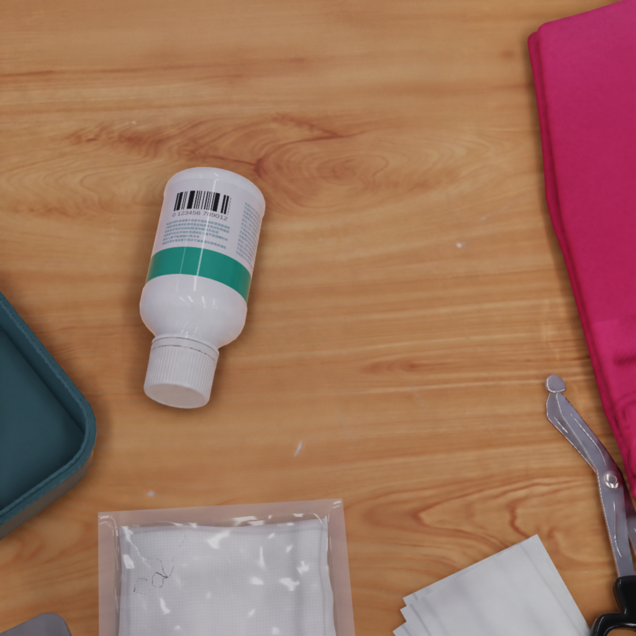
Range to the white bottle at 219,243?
521 mm.
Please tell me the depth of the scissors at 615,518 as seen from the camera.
524 mm.
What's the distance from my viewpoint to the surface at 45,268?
558 mm.
